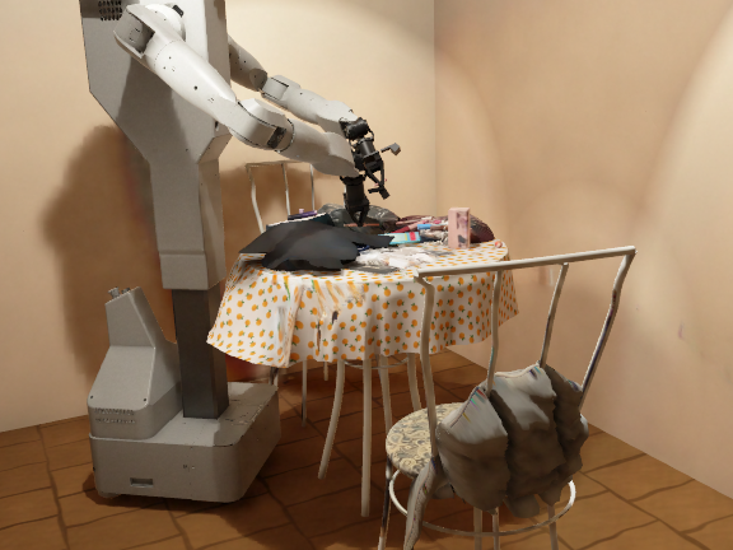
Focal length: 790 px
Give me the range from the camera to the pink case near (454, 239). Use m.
~2.34 metres
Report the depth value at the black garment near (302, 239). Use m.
~2.22 metres
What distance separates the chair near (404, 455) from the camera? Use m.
~1.80 metres
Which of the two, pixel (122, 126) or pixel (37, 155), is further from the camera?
Pixel (37, 155)
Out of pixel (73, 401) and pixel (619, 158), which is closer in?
Pixel (619, 158)
